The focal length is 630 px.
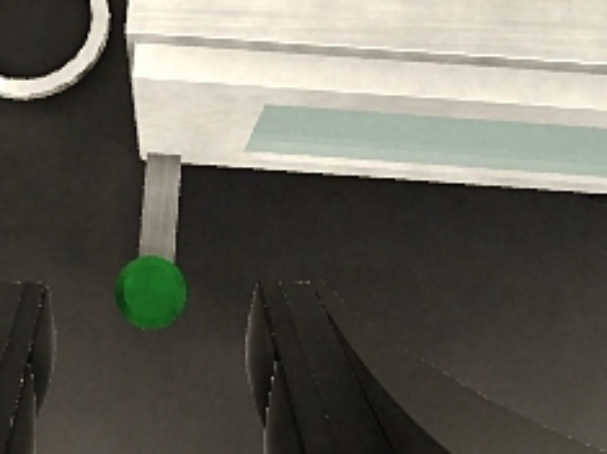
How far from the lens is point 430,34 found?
0.441 feet

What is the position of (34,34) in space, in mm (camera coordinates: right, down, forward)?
(-100, -71, 211)

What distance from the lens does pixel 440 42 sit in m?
0.14

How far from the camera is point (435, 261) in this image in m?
0.23

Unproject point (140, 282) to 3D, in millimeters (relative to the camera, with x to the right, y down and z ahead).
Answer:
(-35, 11, 126)

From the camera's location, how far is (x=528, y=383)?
0.756 feet

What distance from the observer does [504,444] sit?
7.5 cm

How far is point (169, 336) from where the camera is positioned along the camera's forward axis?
20.5 centimetres

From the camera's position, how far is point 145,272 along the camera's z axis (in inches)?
4.98

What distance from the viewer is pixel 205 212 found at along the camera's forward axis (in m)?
0.21

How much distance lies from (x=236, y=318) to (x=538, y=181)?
0.326 ft

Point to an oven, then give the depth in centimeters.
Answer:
[264, 27], 12.7 centimeters
